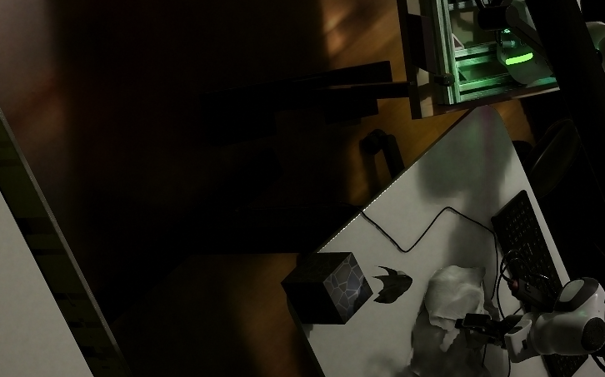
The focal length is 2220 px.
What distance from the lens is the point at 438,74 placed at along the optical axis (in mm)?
4866

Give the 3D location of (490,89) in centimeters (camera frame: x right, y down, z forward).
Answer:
(41.9, -22.1, 495.4)

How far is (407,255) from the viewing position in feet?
15.76

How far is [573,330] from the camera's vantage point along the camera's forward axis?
4541 millimetres

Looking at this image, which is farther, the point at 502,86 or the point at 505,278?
the point at 502,86

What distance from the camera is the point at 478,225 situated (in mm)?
4970

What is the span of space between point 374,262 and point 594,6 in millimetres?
1457

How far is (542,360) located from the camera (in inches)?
201.26

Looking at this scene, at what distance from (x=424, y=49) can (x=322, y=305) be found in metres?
0.66

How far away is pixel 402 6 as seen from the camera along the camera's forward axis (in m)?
4.83

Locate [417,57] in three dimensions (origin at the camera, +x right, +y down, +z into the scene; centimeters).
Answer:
(25.1, -28.6, 482.1)

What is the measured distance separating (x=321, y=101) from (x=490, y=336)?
0.94 m

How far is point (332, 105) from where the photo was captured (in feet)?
18.44

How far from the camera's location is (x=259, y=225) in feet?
16.70

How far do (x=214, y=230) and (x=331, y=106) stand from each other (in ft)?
1.97

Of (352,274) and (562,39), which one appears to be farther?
(352,274)

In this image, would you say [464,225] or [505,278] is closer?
[505,278]
